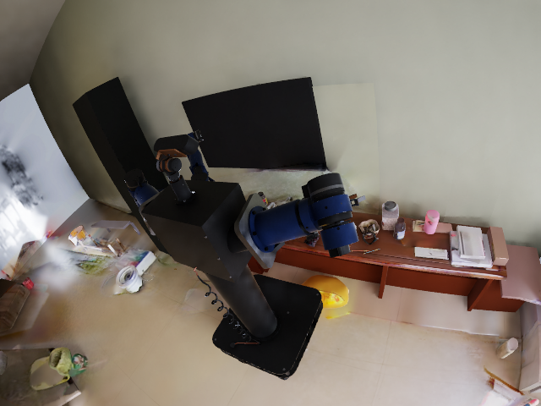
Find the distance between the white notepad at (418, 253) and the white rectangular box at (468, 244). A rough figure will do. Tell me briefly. Around 31 centimeters, point to point.
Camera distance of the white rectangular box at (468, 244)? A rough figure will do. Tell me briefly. Estimated at 103 centimeters.
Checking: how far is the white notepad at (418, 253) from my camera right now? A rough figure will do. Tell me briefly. The white notepad at (418, 253) sits about 115 centimeters away.
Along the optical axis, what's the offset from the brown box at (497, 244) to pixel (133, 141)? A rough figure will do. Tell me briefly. Pixel (133, 141) is 81 centimeters farther back.
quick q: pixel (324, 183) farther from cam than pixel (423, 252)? no
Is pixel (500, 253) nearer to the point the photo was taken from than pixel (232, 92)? yes
